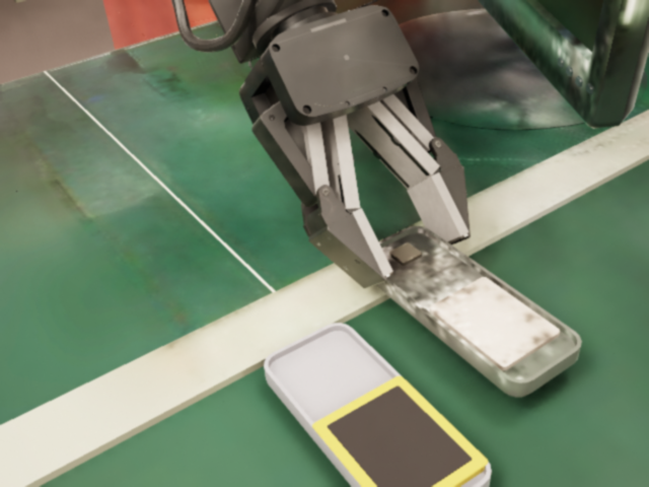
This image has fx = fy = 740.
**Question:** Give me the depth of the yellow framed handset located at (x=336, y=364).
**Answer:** 35.6 centimeters from the camera.

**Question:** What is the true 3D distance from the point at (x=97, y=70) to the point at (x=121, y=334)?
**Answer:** About 36.0 centimeters, straight-line.

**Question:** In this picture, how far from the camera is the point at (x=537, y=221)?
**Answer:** Approximately 45.5 centimeters.

